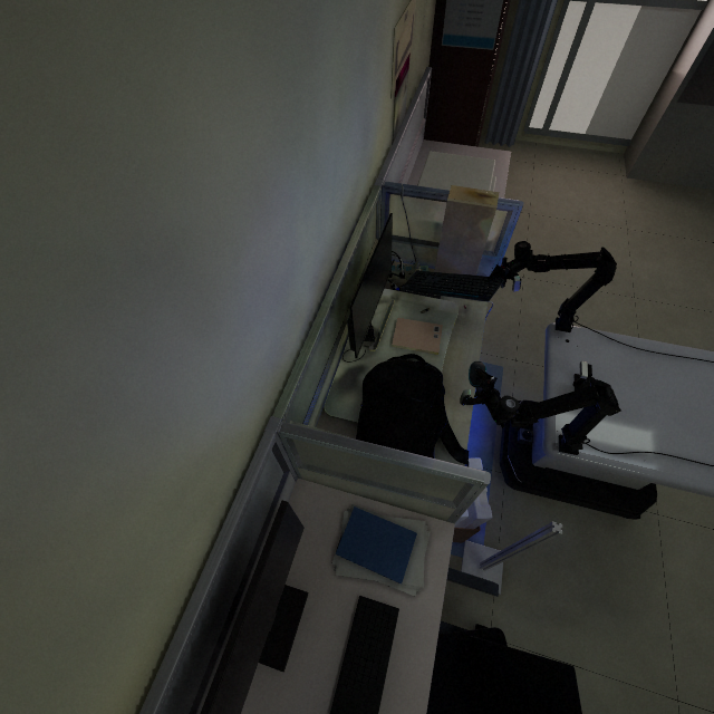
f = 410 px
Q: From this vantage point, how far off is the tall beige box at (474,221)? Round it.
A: 174 cm
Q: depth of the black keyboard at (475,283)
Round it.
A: 176 cm
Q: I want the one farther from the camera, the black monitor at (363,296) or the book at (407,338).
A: The book
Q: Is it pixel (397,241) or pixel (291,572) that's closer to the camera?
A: Pixel (291,572)
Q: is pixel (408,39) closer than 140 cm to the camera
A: No
